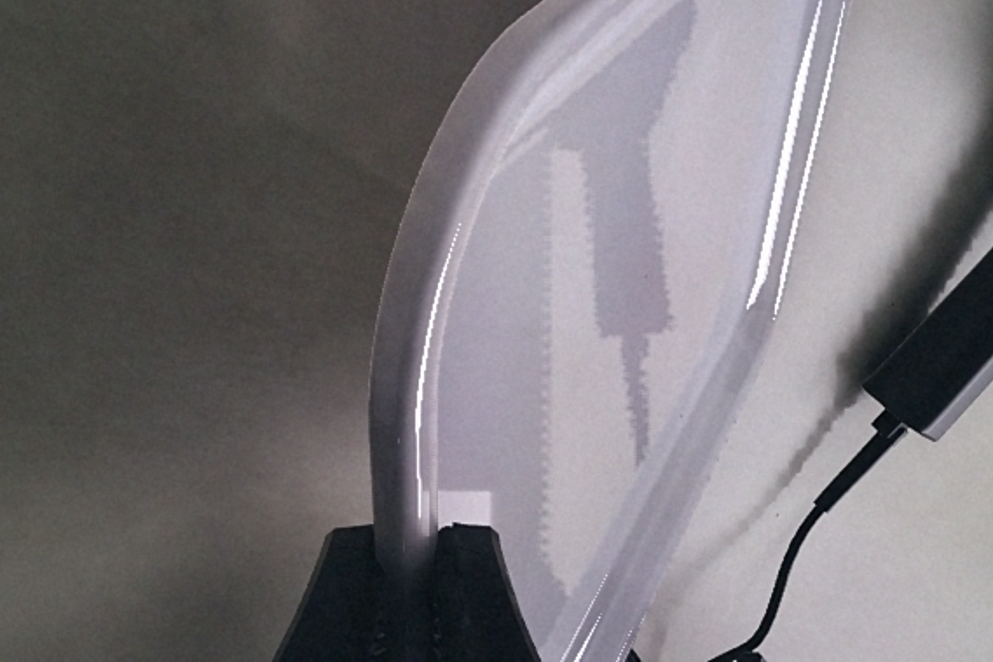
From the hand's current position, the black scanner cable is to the right.
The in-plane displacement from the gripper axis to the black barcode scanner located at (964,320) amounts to 218 mm to the right and 137 mm down.
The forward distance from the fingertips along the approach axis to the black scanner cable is 250 mm.
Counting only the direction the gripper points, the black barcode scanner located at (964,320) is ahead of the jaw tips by 265 mm.
